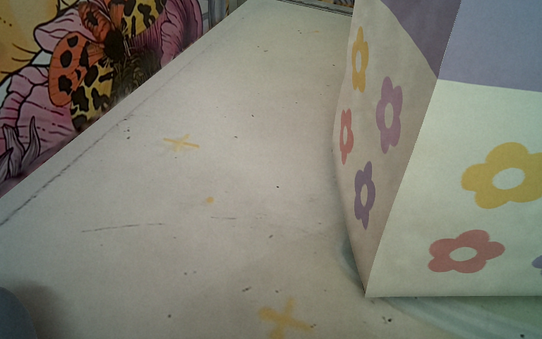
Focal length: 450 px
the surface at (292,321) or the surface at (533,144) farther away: The surface at (292,321).
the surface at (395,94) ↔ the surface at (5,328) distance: 16.3 centimeters.
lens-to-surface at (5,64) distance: 27.4 centimeters.
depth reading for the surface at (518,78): 13.3 centimeters.
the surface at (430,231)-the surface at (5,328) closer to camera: The surface at (5,328).
